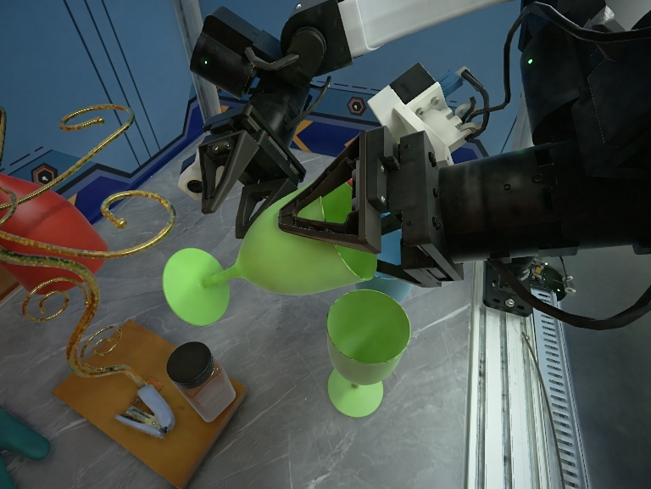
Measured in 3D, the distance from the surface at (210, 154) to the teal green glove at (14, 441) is 0.396 m.
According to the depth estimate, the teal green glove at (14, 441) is 0.379 m from the camera.
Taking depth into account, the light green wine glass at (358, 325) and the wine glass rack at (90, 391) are 0.347 m apart.
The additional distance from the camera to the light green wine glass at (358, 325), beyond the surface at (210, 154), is 0.069 m.
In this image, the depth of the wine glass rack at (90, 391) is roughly 0.419 m.
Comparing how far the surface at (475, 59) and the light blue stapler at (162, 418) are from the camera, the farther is the surface at (475, 59).
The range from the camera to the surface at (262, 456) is 0.392 m.
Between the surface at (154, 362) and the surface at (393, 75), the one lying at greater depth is the surface at (393, 75).
